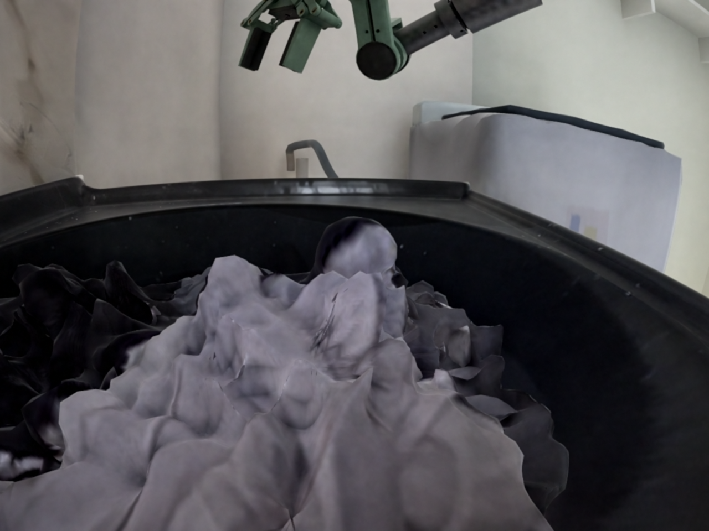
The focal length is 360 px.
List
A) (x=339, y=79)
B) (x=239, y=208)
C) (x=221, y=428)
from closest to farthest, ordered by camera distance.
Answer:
(x=221, y=428) < (x=239, y=208) < (x=339, y=79)

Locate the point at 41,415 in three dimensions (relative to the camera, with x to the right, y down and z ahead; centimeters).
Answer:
(-10.9, 5.2, 8.6)

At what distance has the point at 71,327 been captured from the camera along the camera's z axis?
15.2cm

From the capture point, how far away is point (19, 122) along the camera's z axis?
0.262 metres

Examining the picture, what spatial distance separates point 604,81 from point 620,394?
1643 mm

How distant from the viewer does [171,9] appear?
615 millimetres

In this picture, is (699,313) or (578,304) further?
(578,304)

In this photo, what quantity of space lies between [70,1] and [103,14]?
0.099 meters

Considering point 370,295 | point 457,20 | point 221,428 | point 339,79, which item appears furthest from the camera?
point 339,79

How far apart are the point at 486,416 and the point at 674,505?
0.091m

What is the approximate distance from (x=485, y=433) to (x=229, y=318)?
0.358ft

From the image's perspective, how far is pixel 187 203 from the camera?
0.373m

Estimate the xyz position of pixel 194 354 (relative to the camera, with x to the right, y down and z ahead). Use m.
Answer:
(-0.075, 0.042, 0.157)

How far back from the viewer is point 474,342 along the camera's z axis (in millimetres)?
232

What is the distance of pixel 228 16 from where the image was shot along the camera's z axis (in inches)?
39.56

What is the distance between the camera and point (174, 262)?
346 millimetres

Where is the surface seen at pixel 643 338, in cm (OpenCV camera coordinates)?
(14.3, 3.6, 13.8)

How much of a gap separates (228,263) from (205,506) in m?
0.110

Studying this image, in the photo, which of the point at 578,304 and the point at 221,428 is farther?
the point at 578,304

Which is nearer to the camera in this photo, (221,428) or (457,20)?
(221,428)

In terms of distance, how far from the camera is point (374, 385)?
0.435 ft

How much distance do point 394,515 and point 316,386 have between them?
4.4 cm

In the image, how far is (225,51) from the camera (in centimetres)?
105.0
